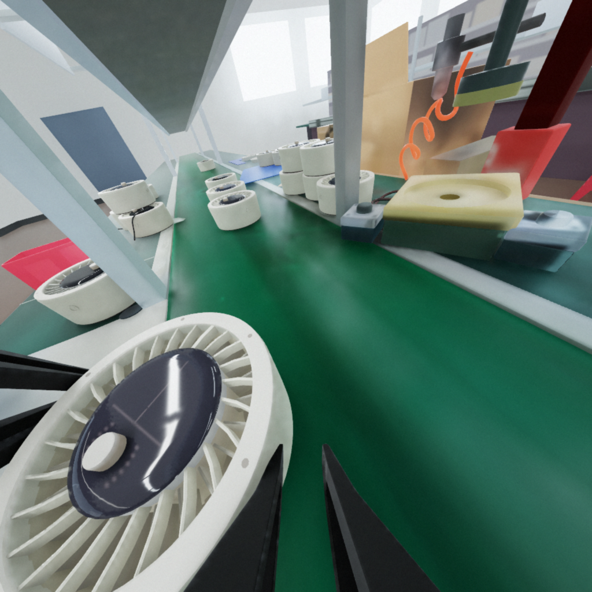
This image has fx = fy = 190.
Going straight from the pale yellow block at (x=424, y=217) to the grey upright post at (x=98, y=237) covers 47.4 cm.
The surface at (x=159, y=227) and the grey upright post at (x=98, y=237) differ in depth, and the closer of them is the grey upright post at (x=98, y=237).
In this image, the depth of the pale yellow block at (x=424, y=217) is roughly 29.8 cm.
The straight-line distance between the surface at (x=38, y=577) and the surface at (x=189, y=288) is 34.4 cm.
